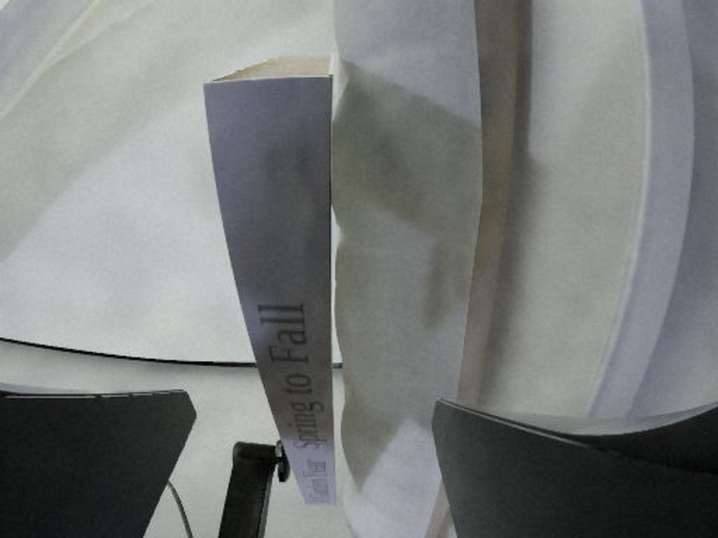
Specify the displacement of the fingertips to the surface at (446, 164), resolved along the gripper's left-right, up-down and forward-back axes.
1) 1.6 in left; 2.5 in up; 1.3 in forward
2) 1.6 in right; 2.5 in down; 1.3 in forward
3) 1.6 in right; 2.5 in up; 1.3 in forward
4) 1.6 in left; 2.5 in down; 1.3 in forward
-> 3
Quick sanity check: is the surface at (473, 282) closer than 6 in to the end effector tips?
1) No
2) Yes
-> 2
How far must I push the gripper forward so the fingertips line up with the surface at (363, 311)?
1) 0.4 in
2) 4.0 in
3) 1.9 in
4) 0.9 in
-> 3
Is the surface at (363, 311) left or right of the robot hand?
1) left
2) right
-> 2
